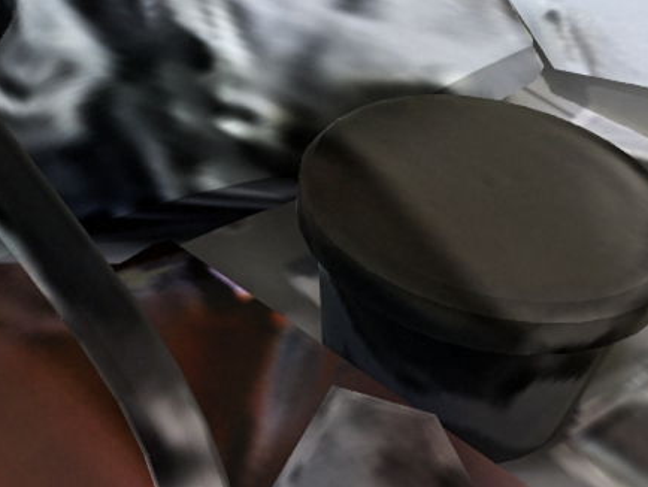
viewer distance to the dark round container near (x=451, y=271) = 119 mm.
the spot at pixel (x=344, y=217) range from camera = 127 mm.
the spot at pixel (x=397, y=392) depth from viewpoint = 138 mm.
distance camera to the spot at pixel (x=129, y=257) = 150 mm.
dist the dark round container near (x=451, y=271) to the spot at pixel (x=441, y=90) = 62 mm.
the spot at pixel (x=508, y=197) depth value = 136 mm.
